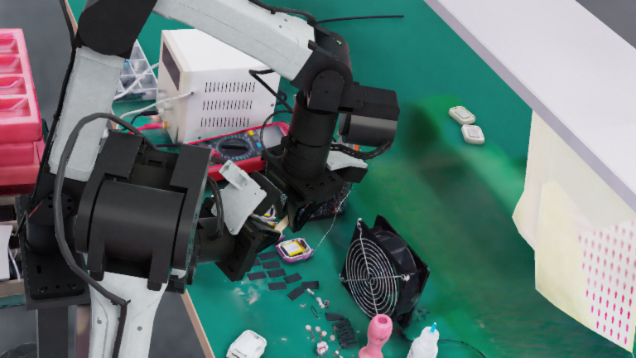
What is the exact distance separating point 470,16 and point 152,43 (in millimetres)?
805

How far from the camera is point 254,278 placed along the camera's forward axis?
119.8 centimetres

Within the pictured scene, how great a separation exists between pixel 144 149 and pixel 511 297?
70.5cm

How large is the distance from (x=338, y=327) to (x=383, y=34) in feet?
2.888

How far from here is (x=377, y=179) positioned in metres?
1.436

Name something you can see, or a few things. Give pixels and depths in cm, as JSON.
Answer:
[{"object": "white watch", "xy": [473, 137], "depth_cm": 157.8}, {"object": "pink stand", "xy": [377, 329], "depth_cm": 107.2}, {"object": "black fan", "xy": [371, 249], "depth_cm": 117.4}]

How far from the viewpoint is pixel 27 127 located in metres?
1.448

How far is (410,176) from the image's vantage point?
1462mm

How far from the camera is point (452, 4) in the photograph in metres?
1.037

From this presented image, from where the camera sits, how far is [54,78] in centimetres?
278.3

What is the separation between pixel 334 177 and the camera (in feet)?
3.576

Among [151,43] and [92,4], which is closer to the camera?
[92,4]

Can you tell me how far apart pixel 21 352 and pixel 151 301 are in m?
1.190

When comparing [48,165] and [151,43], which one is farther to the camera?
[151,43]

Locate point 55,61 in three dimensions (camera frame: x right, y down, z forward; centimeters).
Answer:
(-89.0, -39.8, 286.0)

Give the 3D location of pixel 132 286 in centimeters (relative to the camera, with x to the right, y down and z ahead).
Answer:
(-15.2, 8.8, 68.9)

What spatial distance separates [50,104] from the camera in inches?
105.12

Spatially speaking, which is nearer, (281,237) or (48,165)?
(48,165)
